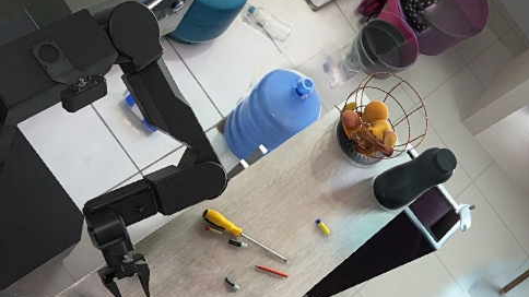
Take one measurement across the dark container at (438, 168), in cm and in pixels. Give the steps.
True span ≈ 9.6 cm
Edge pixels: (406, 162), (424, 192)
Span in pixels = √((424 - 406)² + (192 - 162)²) = 35 px
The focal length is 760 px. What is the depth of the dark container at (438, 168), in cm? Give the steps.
Depth = focal length · true span / span in pixels = 760 · 9.6 / 35 = 208.5 cm
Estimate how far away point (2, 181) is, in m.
2.52
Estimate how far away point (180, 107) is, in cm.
167.6
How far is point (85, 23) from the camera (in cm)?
152.0
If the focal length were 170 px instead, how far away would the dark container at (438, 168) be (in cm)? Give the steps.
Depth = focal length · true span / span in pixels = 170 · 9.6 / 35 = 46.6 cm
